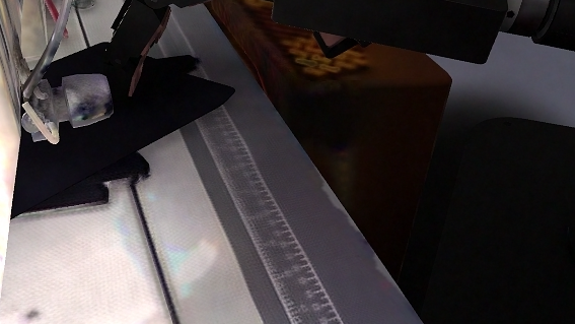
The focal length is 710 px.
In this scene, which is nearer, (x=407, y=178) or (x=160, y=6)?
(x=160, y=6)

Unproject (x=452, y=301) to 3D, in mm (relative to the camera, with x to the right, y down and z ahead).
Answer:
(187, 157, 802)

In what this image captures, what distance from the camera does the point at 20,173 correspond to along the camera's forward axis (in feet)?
1.43

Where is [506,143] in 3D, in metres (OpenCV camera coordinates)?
(0.326, -0.027, 1.055)

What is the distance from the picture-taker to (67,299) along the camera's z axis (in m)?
0.36

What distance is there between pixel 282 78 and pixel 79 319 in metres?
0.70

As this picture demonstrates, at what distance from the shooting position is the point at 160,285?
1.225ft

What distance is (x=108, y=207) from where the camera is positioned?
1.394 feet

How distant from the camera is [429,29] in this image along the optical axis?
0.41 m

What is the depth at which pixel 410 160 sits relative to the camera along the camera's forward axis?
1077mm

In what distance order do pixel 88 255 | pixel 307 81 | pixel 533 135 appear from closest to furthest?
pixel 88 255 < pixel 307 81 < pixel 533 135

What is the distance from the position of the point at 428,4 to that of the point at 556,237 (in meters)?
0.58

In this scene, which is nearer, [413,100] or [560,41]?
[560,41]

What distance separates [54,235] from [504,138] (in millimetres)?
809

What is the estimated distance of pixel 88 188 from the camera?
0.43 m

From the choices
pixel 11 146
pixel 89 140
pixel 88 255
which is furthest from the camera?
pixel 89 140

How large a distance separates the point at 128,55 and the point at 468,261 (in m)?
0.54

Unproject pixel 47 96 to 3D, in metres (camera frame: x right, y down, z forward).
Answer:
(-0.091, -0.024, 0.265)

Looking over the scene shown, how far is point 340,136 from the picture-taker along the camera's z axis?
1038 mm

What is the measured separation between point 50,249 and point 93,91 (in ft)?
0.50

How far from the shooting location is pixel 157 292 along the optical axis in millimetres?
370

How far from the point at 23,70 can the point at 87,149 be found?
0.690 feet

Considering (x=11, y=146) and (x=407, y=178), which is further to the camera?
(x=407, y=178)
